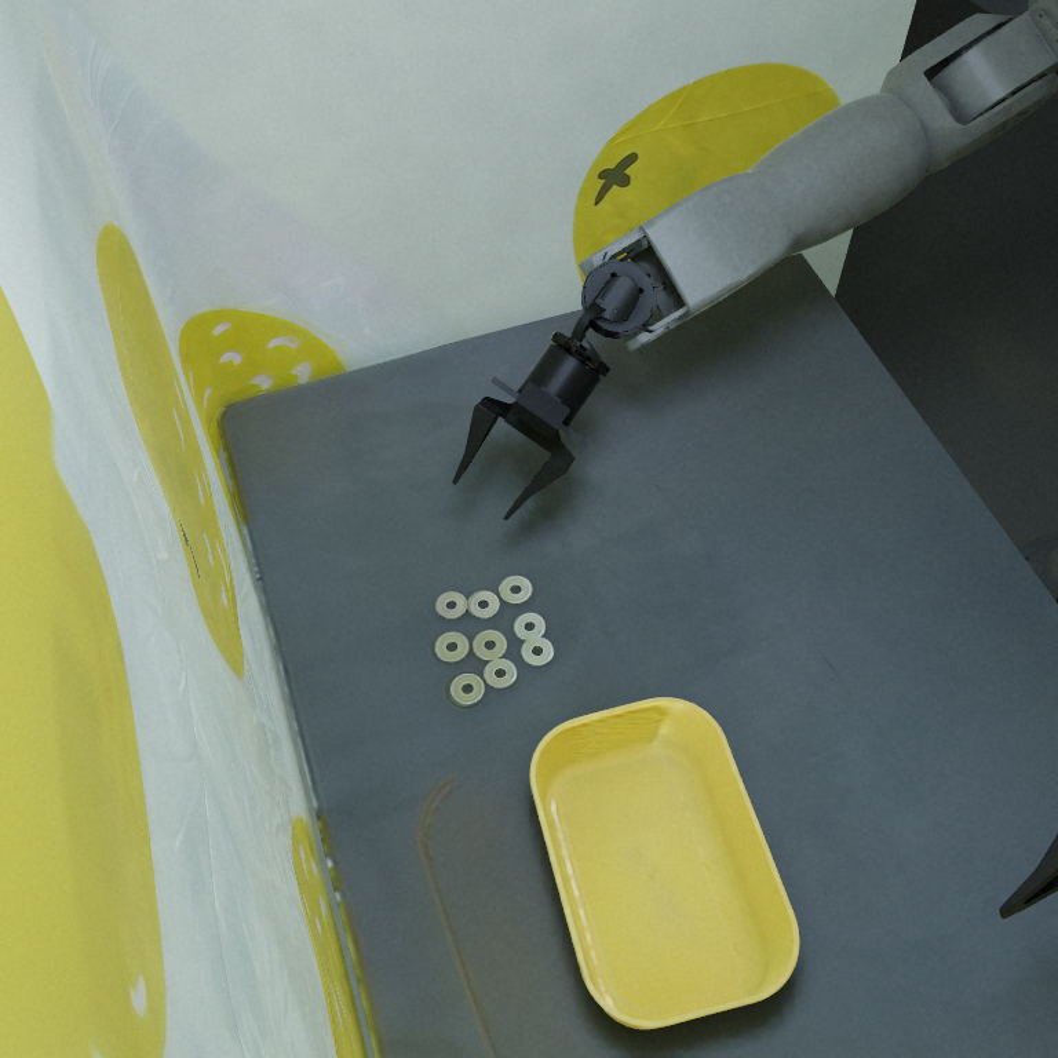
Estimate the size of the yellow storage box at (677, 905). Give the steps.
Physical span ~ 24.6 cm
Edges: (622, 705), (707, 1015)
Span in the image = sqrt((707 - 622)**2 + (1015 - 705)**2) = 321 px
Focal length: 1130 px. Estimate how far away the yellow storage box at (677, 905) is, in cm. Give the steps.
Depth = focal length * physical span / span in the image = 1130 * 24.6 / 321 = 86.6 cm
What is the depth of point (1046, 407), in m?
2.21
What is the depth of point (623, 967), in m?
0.89
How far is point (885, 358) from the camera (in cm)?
228.7
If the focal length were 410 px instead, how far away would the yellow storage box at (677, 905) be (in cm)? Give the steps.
Depth = focal length * physical span / span in the image = 410 * 24.6 / 321 = 31.4 cm
